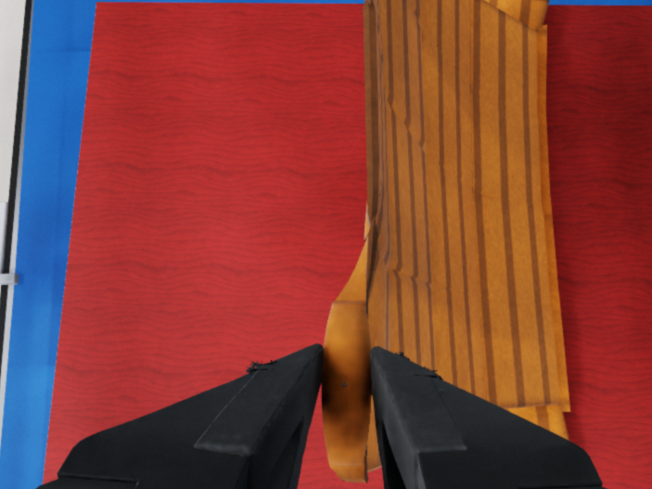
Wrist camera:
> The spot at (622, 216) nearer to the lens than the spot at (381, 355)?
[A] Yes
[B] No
B
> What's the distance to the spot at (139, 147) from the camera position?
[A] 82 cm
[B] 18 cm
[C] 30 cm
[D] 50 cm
D
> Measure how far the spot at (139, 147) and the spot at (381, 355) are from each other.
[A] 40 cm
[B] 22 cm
A
